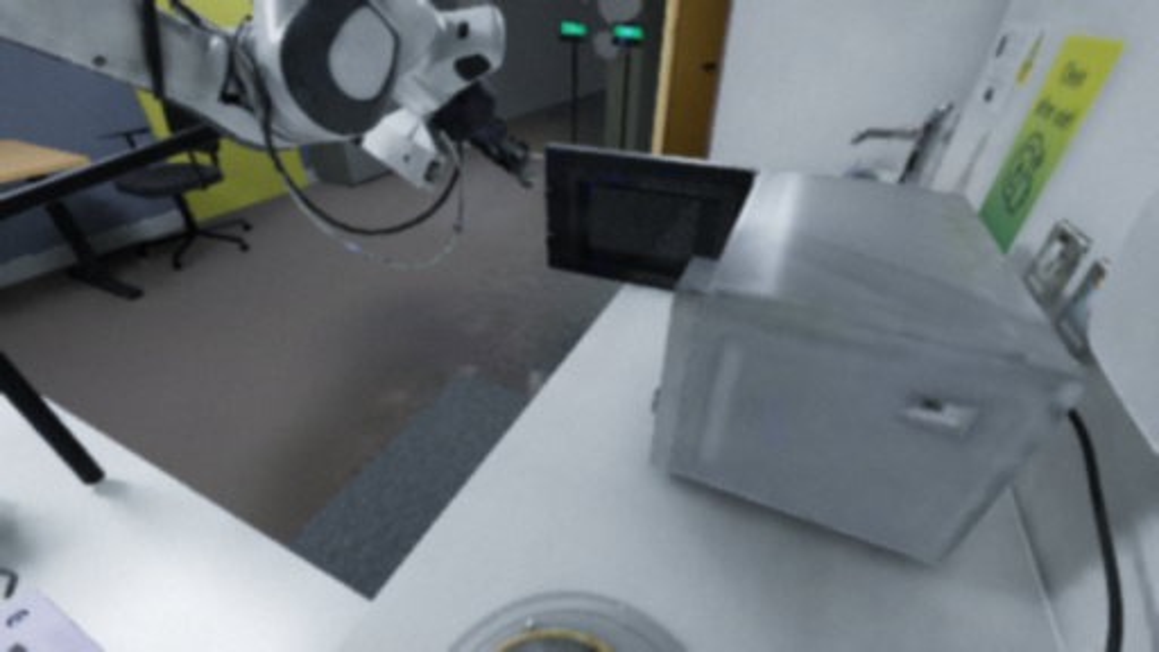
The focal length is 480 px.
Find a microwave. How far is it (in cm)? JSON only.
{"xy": [852, 331], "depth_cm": 37.5}
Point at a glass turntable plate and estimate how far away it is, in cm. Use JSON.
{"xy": [623, 628], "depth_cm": 41.7}
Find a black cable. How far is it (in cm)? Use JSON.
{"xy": [1110, 571], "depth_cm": 34.5}
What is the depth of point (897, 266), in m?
0.453
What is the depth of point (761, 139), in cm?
134.0
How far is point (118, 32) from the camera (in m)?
0.334
